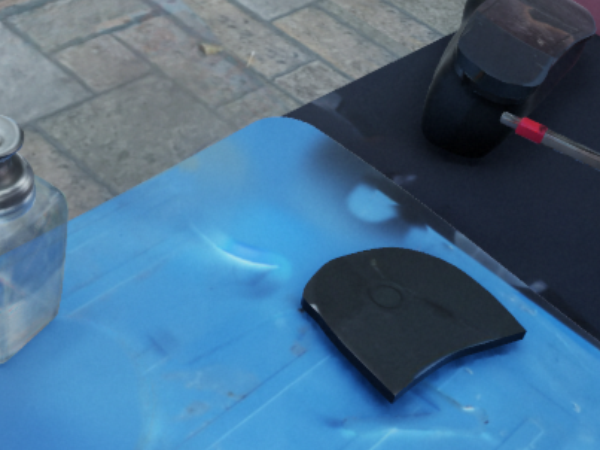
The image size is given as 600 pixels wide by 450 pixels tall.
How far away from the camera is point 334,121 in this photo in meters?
0.720

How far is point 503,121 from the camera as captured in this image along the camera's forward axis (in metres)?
0.587

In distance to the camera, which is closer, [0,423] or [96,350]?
[0,423]

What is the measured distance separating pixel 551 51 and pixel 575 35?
0.047 metres

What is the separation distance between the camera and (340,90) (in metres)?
0.751

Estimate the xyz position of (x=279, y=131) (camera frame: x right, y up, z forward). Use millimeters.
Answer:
(-14, 60, 633)

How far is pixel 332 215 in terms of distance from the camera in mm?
583

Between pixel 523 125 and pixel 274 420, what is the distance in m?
0.240

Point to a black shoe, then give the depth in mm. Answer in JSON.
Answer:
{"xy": [530, 35], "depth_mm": 742}

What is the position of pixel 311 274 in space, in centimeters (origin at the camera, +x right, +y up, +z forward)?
(0.7, -2.8, 54.3)

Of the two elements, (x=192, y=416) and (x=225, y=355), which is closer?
(x=192, y=416)

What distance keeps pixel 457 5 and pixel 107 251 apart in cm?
140.3

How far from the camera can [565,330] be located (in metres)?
0.553

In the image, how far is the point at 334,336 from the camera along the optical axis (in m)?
0.498

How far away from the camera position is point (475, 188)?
2.283 ft

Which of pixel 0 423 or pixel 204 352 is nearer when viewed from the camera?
pixel 0 423

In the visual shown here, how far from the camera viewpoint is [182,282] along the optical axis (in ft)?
1.700

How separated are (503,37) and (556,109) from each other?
0.363ft
